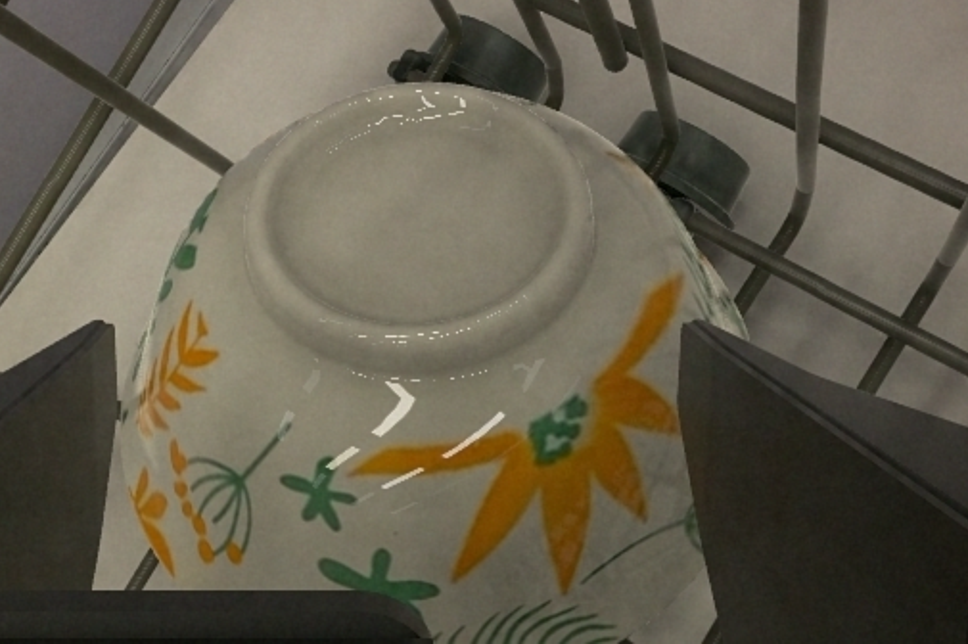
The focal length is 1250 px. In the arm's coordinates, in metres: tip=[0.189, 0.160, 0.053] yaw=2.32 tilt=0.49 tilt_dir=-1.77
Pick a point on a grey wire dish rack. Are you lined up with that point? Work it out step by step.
Grey wire dish rack: at (717, 175)
Going straight down, the gripper lands at: (454, 395)
Offset right in the picture ≈ 0.038 m
Offset up in the picture ≈ 0.056 m
Picture right, in the arm's axes = (cos(yaw), sin(yaw)) = (cos(2.32), sin(2.32)) = (-0.681, 0.732)
Picture up, in the arm's axes = (-sin(yaw), cos(yaw)) = (-0.732, -0.681)
Move = offset right × picture right + offset up × picture up = 0.038 × (-0.681, 0.732) + 0.056 × (-0.732, -0.681) = (-0.067, -0.010) m
Target = tip + move = (0.189, 0.160) + (-0.067, -0.010) = (0.122, 0.150) m
Length of the move = √((-0.067)² + (-0.010)²) = 0.068 m
Lined up (within 0.02 m)? 0.068 ≥ 0.02, so no
